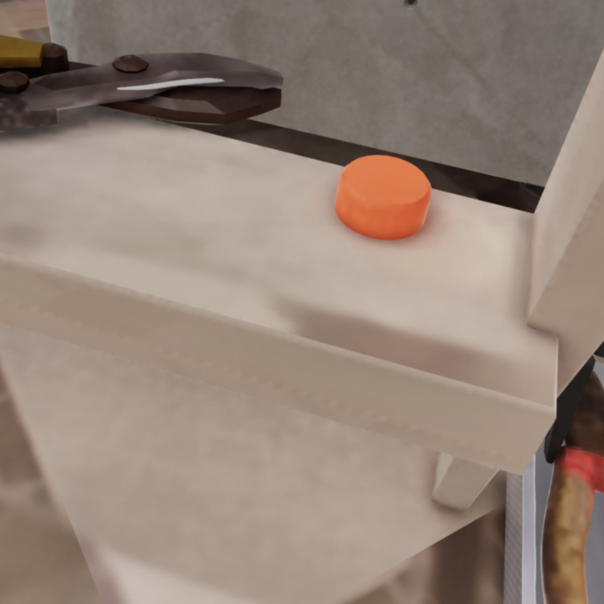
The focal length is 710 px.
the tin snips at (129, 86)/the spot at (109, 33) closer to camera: the tin snips at (129, 86)
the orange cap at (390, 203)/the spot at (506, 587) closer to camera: the orange cap at (390, 203)
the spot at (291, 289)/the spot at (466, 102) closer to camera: the spot at (291, 289)
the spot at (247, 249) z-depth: 20 cm
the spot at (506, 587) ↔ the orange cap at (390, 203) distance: 25 cm
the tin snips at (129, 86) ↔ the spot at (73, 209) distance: 5 cm
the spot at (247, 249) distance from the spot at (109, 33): 41 cm
